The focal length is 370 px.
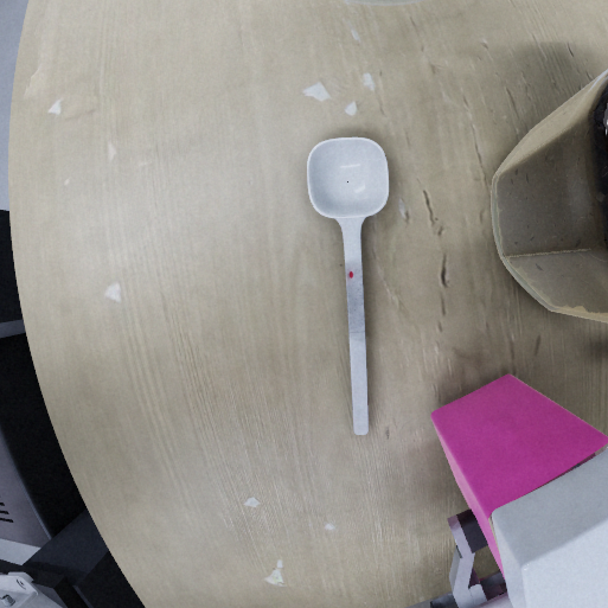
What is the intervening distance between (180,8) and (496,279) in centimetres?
30.0

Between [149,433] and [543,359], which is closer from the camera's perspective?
[543,359]

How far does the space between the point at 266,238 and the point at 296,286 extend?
0.03 metres

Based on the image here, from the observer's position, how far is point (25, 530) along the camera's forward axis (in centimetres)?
39.2

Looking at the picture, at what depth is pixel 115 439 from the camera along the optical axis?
0.24 meters

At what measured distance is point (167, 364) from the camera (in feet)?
0.76

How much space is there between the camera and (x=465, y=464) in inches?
5.24

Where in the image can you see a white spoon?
[357,180]

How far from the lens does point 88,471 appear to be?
0.818 feet

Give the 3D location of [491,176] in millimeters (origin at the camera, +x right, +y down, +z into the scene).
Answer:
(113, -78, 195)

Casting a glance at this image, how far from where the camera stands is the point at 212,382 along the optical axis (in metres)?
0.23

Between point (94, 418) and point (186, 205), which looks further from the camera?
point (94, 418)

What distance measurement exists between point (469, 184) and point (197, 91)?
18.6 cm

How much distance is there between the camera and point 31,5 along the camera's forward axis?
0.746 ft

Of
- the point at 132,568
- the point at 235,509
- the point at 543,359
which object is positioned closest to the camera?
the point at 543,359

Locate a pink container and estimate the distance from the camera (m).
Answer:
(523, 432), 0.129 m

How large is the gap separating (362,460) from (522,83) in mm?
273

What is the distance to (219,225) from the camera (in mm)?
218

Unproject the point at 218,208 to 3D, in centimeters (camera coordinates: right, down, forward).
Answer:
(-5.3, -5.9, 21.7)
